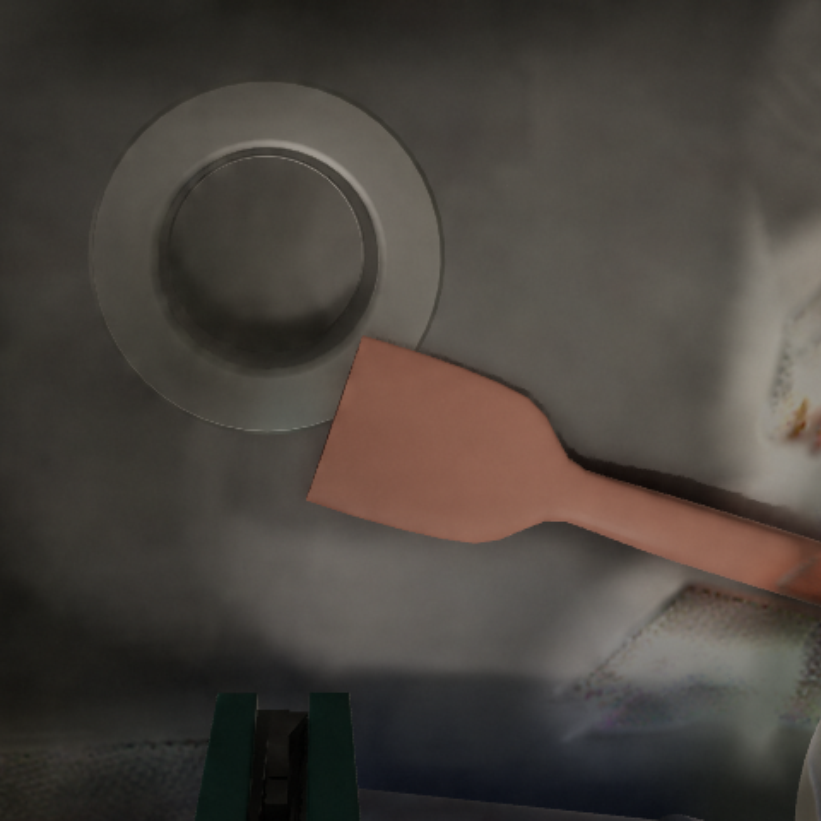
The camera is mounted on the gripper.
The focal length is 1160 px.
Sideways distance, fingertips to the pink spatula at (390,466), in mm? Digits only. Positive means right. 19
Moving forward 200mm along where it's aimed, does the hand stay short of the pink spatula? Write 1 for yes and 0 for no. 0
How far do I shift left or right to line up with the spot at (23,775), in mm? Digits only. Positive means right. -77
